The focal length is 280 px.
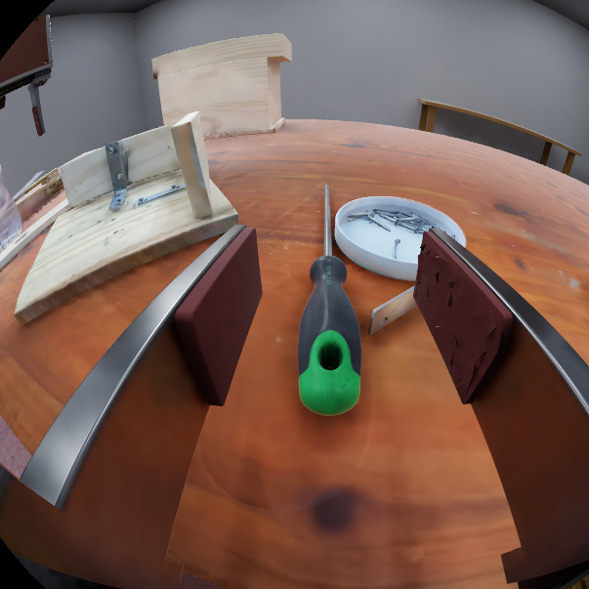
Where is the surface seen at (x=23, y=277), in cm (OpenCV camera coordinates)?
(-29.5, -1.9, 20.0)

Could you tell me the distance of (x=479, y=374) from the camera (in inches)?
1.54

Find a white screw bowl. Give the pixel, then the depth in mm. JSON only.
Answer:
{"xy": [374, 248], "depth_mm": 181}

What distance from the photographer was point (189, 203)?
223mm

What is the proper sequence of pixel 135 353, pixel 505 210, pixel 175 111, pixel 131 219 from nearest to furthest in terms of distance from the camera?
pixel 135 353
pixel 131 219
pixel 505 210
pixel 175 111

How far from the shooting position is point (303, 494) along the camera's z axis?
8.1 cm

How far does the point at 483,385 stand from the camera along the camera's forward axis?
0.039 metres

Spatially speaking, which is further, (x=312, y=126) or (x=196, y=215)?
(x=312, y=126)

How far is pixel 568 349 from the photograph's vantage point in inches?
0.94

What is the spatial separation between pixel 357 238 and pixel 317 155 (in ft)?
0.758

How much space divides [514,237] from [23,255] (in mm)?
559

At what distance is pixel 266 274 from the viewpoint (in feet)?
0.557

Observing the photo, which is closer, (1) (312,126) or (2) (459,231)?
(2) (459,231)

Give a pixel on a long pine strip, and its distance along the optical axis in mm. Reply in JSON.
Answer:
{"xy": [21, 241], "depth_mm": 252}

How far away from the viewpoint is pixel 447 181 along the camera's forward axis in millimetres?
293

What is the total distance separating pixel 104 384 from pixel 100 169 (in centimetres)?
36.2

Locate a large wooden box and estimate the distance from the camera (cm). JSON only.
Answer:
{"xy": [212, 83], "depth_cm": 43.3}

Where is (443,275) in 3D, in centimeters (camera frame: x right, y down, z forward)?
(3.3, -0.4, 5.5)

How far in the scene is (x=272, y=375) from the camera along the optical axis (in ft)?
0.391

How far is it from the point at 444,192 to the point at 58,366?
0.375m
